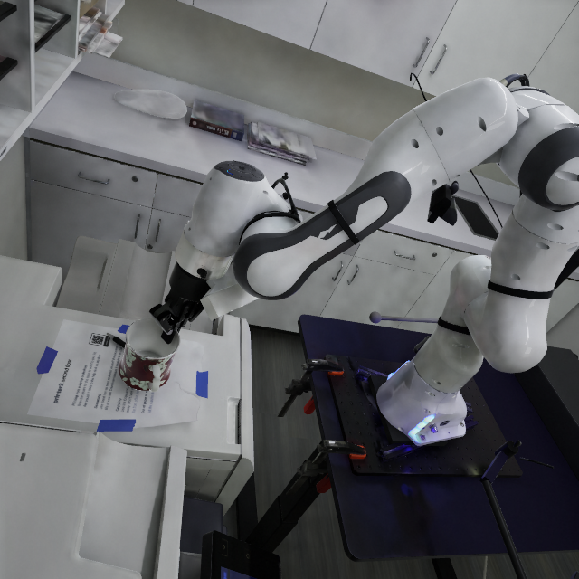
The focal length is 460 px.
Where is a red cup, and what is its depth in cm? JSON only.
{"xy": [146, 369], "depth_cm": 78.0}
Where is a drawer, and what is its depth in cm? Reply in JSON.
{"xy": [405, 253], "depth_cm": 211.1}
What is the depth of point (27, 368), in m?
0.80
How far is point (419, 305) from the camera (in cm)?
235.9
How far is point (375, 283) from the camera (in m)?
2.23
